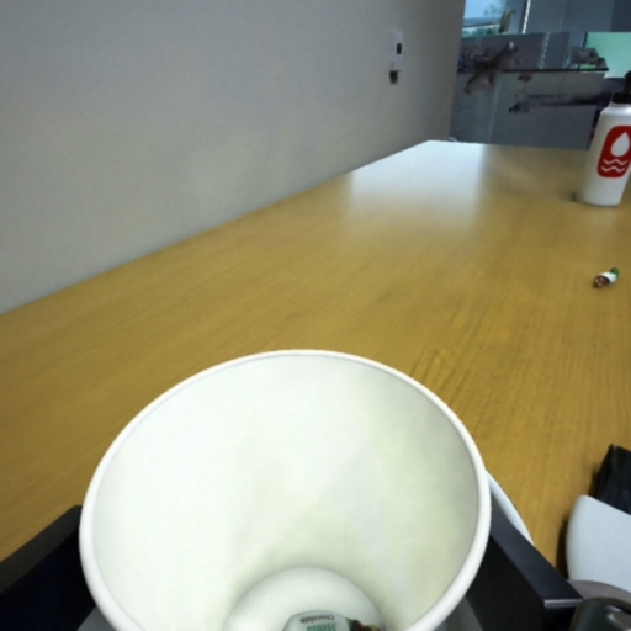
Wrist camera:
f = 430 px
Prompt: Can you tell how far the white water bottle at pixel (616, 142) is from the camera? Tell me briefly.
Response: Looking through the camera, the white water bottle at pixel (616, 142) is about 940 mm away.

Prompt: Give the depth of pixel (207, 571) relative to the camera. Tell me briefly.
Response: The camera is separated from pixel (207, 571) by 145 mm.

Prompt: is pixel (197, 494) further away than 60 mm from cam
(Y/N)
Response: Y.

